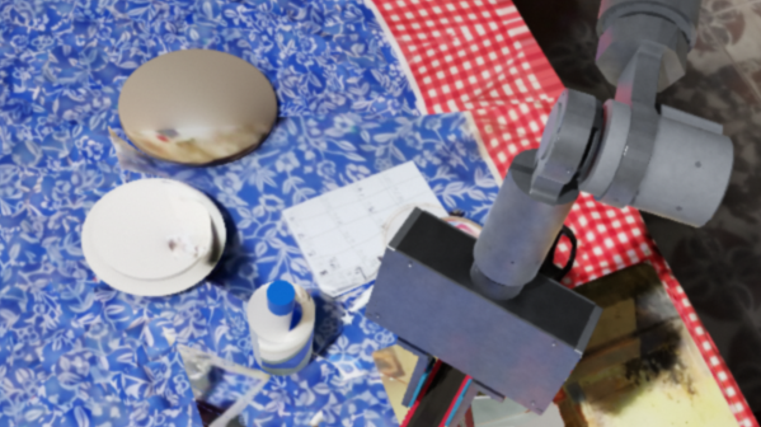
Q1. Does the low round white container at (x=137, y=247) measure wider than 30 centimetres across? Answer yes or no.
A1. no

